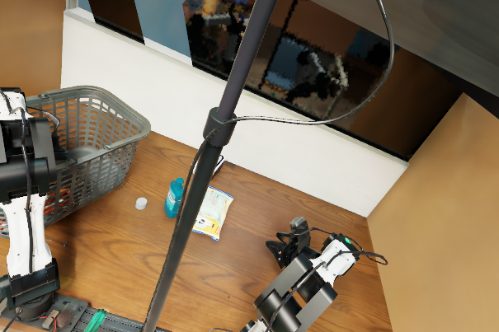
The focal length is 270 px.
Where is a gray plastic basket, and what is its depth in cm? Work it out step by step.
Position in the image: (98, 178)
Edge pixels: (83, 85), (100, 197)
Size in the image = sqrt((100 - 83)**2 + (197 - 85)**2) = 113 px
True size ~ 37.7 cm
Depth = focal length * true size / size in the image = 270 * 37.7 / 113 = 90.1 cm
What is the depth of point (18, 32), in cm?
93.0
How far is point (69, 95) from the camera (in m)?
0.877
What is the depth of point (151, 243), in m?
0.878
